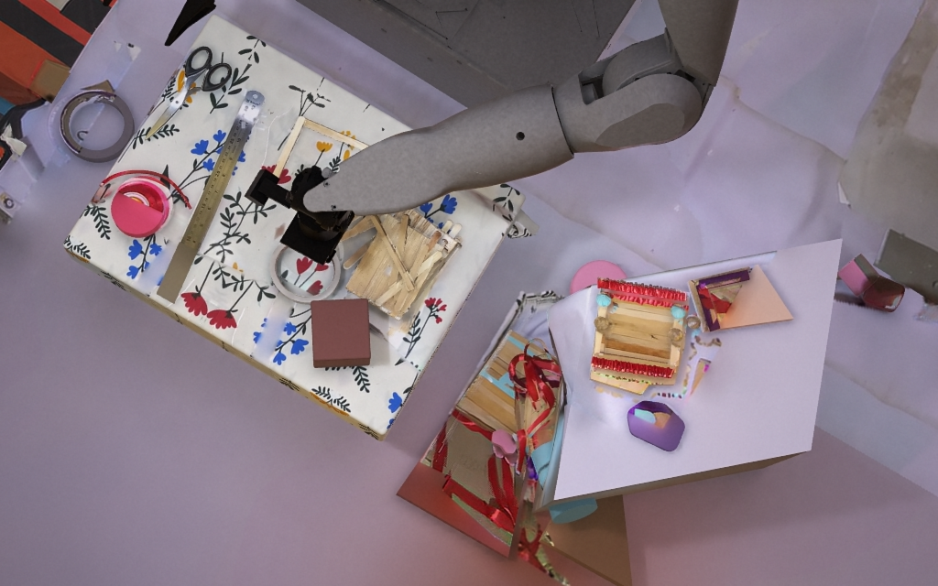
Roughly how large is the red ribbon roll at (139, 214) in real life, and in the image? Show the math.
Physical size ≈ 7.5 cm
Edges: (126, 186), (150, 235)
Size in pixels = √((150 − 126)² + (235 − 186)²) = 55 px
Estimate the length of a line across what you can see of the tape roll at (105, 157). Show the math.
Physical size ≈ 11.1 cm
Edges: (76, 155), (115, 94)
Size in pixels = √((115 − 76)² + (155 − 94)²) = 72 px
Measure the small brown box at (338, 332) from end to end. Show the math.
Physical size ≈ 7.8 cm
Edges: (312, 334), (369, 331)
Size in pixels = √((369 − 312)² + (334 − 331)²) = 57 px
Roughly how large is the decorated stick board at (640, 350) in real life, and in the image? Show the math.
Physical size ≈ 15.1 cm
Edges: (634, 393), (651, 284)
Size in pixels = √((651 − 634)² + (393 − 284)²) = 110 px
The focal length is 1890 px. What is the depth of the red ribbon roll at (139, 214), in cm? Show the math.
Depth = focal length × physical size / size in pixels = 1890 × 7.5 / 55 = 257.7 cm
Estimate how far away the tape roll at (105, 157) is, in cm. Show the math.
Depth = focal length × physical size / size in pixels = 1890 × 11.1 / 72 = 291.4 cm
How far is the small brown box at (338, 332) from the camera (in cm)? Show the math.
Depth = focal length × physical size / size in pixels = 1890 × 7.8 / 57 = 258.6 cm
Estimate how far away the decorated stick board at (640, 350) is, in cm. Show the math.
Depth = focal length × physical size / size in pixels = 1890 × 15.1 / 110 = 259.4 cm
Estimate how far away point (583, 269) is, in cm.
286.4
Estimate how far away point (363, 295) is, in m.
2.613
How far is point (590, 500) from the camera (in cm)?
269.0
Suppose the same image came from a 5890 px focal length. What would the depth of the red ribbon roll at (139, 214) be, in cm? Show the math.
Depth = focal length × physical size / size in pixels = 5890 × 7.5 / 55 = 803.2 cm
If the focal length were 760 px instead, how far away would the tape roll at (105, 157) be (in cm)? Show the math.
Depth = focal length × physical size / size in pixels = 760 × 11.1 / 72 = 117.2 cm
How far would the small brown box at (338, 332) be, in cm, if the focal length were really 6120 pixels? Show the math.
Depth = focal length × physical size / size in pixels = 6120 × 7.8 / 57 = 837.5 cm
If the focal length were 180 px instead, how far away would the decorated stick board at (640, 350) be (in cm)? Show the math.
Depth = focal length × physical size / size in pixels = 180 × 15.1 / 110 = 24.7 cm
